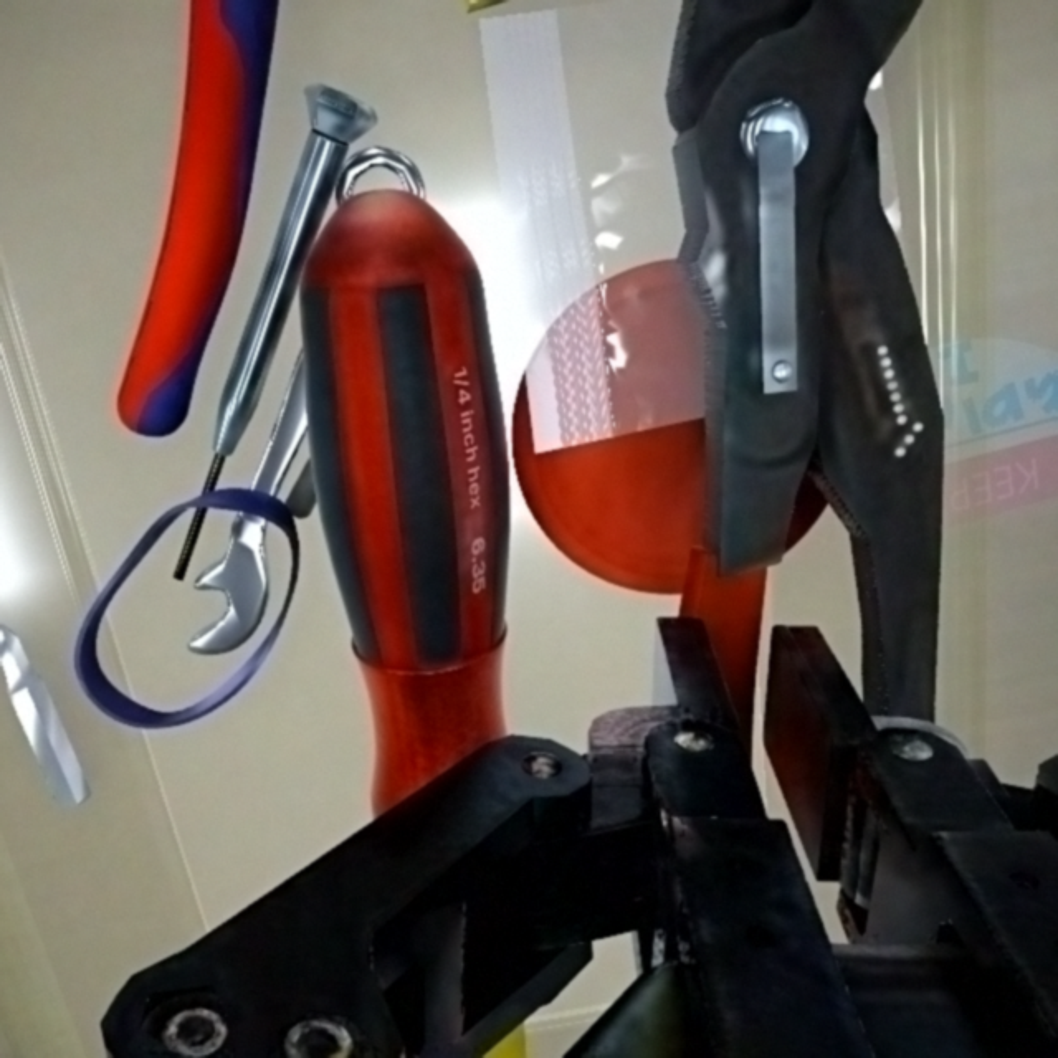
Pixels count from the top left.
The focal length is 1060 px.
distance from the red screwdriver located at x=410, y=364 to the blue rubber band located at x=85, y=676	4 inches
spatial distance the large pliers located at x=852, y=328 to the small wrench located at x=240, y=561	4 inches
